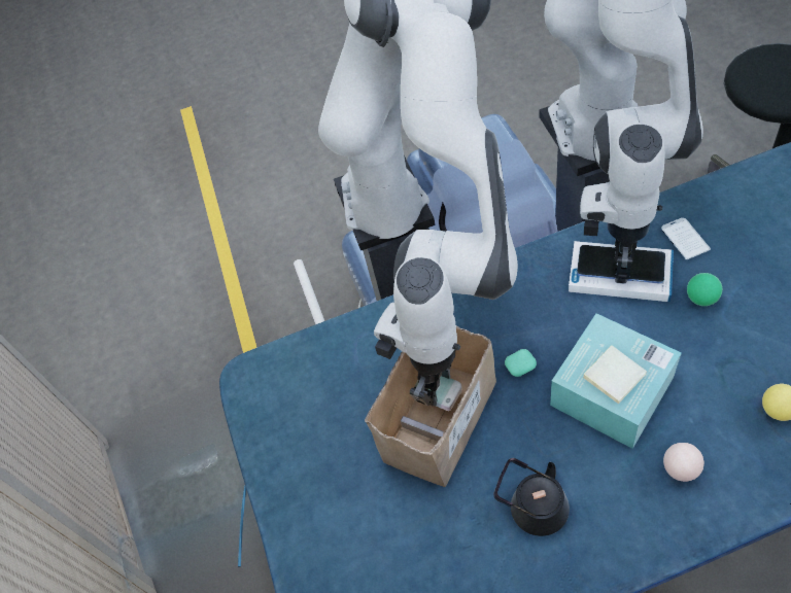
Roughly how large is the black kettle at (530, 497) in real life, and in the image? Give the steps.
Actual size ≈ 12.7 cm
Edges: (493, 493), (568, 501)
Size in the image = √((568 - 493)² + (501 - 493)²) = 75 px
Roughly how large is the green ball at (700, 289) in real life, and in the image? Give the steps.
Actual size ≈ 6.1 cm
Edges: (687, 289), (721, 289)
Size in the image = 721 - 687 = 34 px
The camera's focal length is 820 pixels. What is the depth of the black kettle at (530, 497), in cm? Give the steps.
Distance from the camera = focal length × actual size / size in the image = 820 × 12.7 / 75 = 138.9 cm
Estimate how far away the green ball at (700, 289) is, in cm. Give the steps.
Distance from the camera = focal length × actual size / size in the image = 820 × 6.1 / 34 = 147.1 cm
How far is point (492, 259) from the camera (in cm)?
122.2
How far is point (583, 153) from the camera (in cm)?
177.9
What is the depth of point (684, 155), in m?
1.423
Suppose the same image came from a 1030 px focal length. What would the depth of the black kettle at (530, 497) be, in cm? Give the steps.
Distance from the camera = focal length × actual size / size in the image = 1030 × 12.7 / 75 = 174.4 cm
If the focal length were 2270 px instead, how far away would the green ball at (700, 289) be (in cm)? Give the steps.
Distance from the camera = focal length × actual size / size in the image = 2270 × 6.1 / 34 = 407.3 cm
